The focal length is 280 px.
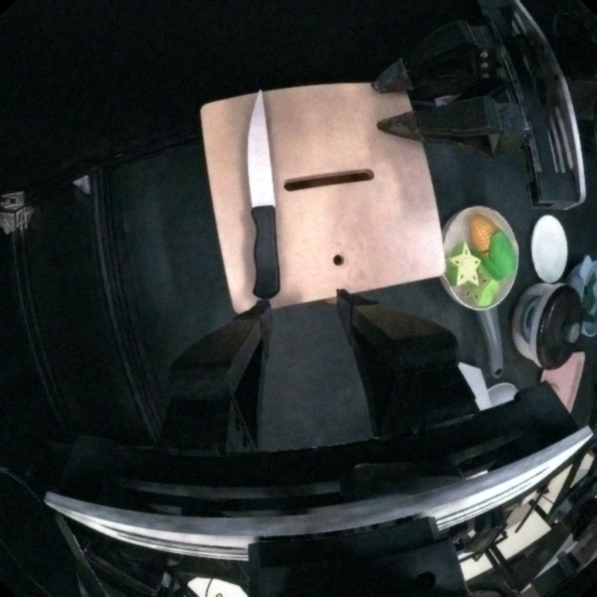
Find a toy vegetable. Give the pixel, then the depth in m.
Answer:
(494, 257), 0.251 m

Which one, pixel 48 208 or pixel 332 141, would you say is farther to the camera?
pixel 48 208

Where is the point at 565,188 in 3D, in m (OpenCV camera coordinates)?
(0.136, -0.056, 0.090)

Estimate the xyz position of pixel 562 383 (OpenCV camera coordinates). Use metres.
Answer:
(0.480, 0.155, 0.337)

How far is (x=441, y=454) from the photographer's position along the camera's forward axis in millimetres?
54

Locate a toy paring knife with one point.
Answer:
(260, 153)

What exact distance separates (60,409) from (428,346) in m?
0.450

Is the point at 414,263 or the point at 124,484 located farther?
the point at 414,263

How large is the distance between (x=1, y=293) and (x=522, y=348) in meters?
0.694

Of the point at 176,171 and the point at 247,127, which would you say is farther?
the point at 176,171

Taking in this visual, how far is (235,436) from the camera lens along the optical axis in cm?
7.3

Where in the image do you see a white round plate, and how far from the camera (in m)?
(542, 239), 0.293 m

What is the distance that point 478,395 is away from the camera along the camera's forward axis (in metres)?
0.256

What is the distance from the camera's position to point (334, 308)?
29.3 centimetres

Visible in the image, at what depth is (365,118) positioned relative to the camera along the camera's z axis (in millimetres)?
162

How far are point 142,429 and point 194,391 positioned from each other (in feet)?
1.064

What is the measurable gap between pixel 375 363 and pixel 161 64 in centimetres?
24.2

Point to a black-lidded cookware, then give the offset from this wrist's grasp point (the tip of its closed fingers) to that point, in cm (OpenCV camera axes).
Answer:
[558, 347], offset (32.4, 6.0, 9.6)

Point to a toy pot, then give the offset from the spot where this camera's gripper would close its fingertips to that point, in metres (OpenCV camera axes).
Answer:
[534, 304], offset (0.278, 0.006, 0.106)

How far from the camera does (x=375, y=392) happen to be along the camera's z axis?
0.342 feet

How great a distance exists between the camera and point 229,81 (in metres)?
0.189

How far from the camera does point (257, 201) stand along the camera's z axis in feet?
0.524
